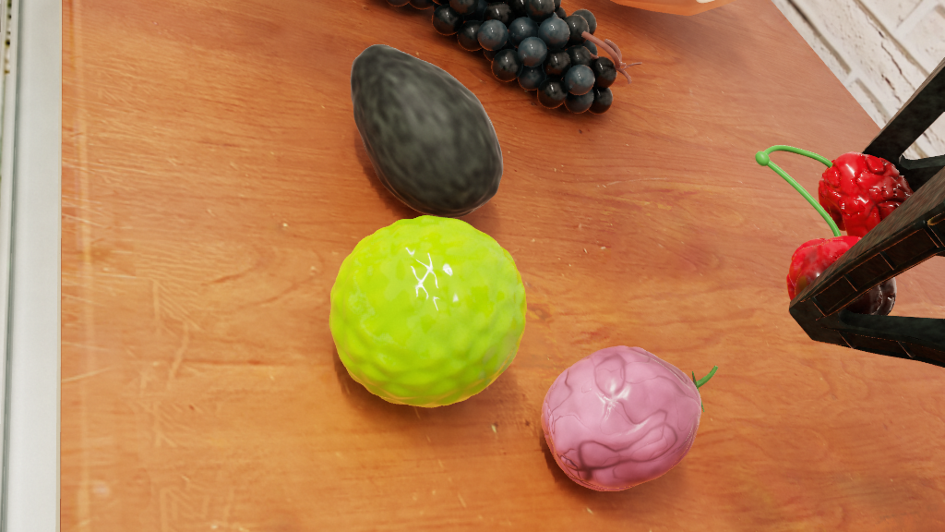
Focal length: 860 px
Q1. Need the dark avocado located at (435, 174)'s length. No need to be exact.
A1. About 3 inches.

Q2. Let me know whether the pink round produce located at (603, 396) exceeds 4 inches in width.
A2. No.

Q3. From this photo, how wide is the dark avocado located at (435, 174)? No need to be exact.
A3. About 2 inches.

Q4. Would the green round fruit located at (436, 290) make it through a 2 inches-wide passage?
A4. No.

